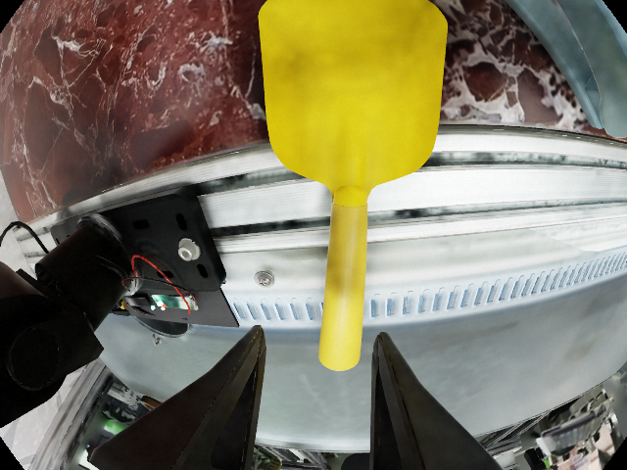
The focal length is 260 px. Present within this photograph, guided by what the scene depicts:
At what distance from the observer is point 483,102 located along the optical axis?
9.5 centimetres

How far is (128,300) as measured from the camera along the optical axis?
186 millimetres

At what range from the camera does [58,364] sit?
0.072 m

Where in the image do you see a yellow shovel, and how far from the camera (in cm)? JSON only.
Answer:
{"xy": [334, 100], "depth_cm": 9.9}

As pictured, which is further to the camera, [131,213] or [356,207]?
[131,213]

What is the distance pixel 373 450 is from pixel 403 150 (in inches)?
4.81

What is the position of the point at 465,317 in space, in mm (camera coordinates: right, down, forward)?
(115, 62, 163)

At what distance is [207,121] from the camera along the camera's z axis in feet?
0.383

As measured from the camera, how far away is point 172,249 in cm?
14.5

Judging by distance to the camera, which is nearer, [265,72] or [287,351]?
[265,72]

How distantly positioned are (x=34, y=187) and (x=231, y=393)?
304 millimetres

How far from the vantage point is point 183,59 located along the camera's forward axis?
0.099 metres

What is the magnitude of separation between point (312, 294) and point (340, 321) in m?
0.035

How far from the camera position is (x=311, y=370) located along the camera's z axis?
21.5 cm

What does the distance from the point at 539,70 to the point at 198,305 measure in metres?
0.275

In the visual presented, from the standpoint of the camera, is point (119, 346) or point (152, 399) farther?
point (152, 399)

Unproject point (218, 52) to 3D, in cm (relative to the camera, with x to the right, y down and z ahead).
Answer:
(-4.6, -9.0, 9.8)

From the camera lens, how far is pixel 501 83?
0.288 ft
